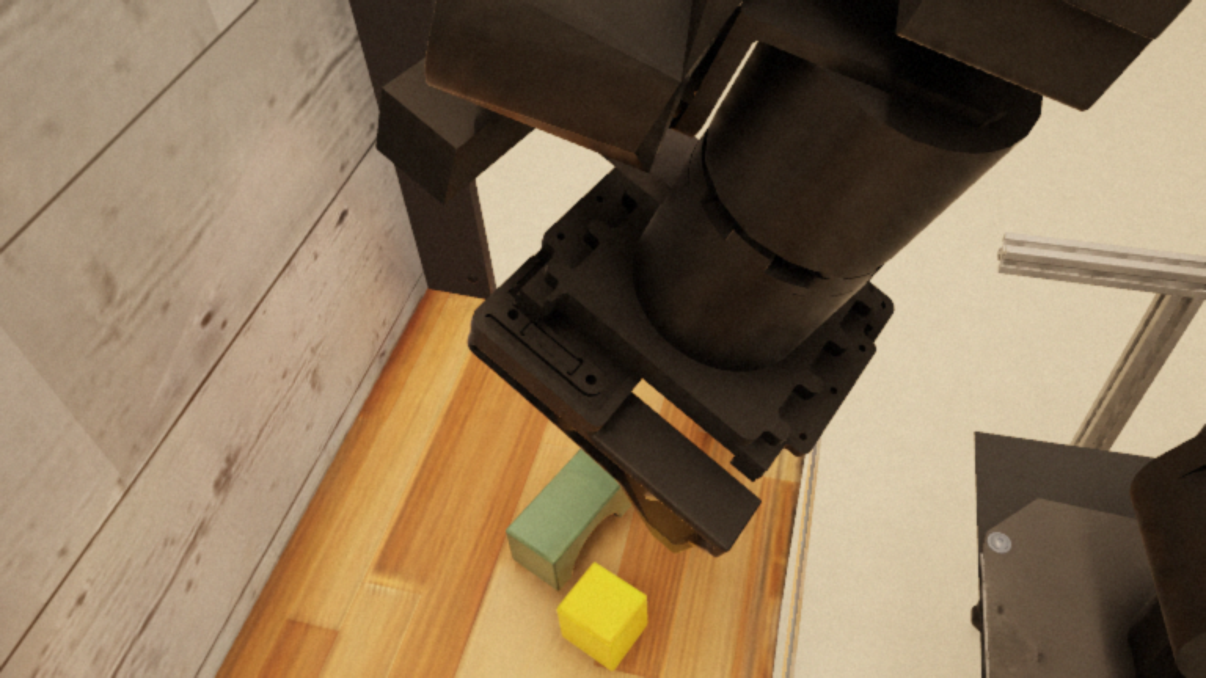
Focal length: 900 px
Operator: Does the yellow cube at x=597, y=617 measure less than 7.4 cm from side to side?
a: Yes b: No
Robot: a
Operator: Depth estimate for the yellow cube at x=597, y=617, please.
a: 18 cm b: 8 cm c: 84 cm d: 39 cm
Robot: d
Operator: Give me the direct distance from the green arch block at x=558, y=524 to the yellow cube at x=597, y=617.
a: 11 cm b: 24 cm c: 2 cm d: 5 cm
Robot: d
